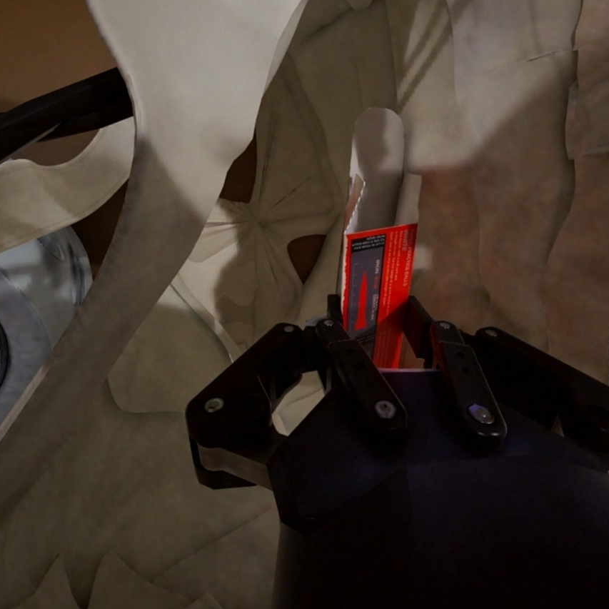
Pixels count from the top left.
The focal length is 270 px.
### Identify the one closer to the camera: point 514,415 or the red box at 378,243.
It's point 514,415.

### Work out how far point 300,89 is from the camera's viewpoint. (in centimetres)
I'd say 25.1 centimetres.

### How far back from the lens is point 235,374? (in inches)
About 3.6 inches from the camera.

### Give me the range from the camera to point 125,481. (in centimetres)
I'd say 10.8 centimetres.

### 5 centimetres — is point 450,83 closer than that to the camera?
no

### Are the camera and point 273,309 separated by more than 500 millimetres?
no

